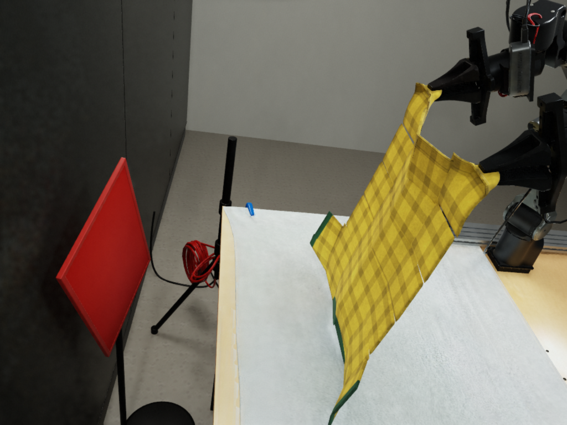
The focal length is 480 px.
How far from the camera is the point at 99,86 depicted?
1044 mm

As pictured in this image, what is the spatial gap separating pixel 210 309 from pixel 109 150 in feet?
3.138

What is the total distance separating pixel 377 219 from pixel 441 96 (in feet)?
0.756

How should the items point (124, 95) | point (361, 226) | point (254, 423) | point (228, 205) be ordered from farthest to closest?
point (228, 205)
point (124, 95)
point (361, 226)
point (254, 423)

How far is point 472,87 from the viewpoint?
77.2 centimetres

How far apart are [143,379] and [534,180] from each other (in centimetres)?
146.7

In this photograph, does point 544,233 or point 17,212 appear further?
point 544,233

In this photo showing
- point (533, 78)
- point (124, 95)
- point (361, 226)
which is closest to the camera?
point (533, 78)

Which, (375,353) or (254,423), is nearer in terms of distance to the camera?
(254,423)

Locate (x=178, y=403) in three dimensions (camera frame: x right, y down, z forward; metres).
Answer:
(-0.349, 0.636, 1.600)

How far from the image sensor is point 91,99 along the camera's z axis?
0.998 m

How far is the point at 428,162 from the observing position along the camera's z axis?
0.669 metres

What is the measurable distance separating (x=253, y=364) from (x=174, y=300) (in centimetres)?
119.3

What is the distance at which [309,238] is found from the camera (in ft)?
3.842

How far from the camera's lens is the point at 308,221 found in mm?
1230

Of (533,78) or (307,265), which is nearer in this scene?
(533,78)

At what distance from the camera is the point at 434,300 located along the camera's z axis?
3.473ft

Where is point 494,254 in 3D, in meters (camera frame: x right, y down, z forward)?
(0.534, 0.106, 1.222)

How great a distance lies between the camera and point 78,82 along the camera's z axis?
2.972 ft

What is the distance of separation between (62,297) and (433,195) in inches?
28.53

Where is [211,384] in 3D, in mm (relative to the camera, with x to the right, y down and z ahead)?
(-250, 601, 1678)

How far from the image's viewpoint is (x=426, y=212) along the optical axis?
67.9 cm

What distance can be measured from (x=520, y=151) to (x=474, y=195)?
76 mm
